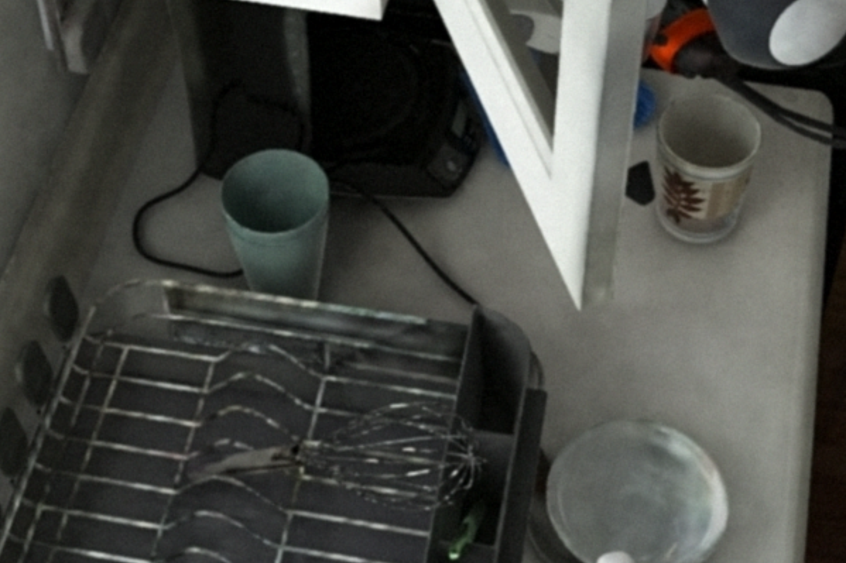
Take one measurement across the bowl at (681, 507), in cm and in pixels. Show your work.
Actual size ≈ 13.8 cm
Edge pixels: (546, 490), (728, 499)
Size in pixels = √((728 - 546)² + (499 - 490)²) = 182 px
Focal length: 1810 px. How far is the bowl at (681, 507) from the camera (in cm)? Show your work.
Depth = focal length × actual size / size in pixels = 1810 × 13.8 / 182 = 137.2 cm
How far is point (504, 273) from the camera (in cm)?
157.6
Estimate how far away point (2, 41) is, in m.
1.400
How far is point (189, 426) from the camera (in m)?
1.464
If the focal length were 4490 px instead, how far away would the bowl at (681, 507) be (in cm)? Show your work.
Depth = focal length × actual size / size in pixels = 4490 × 13.8 / 182 = 340.5 cm
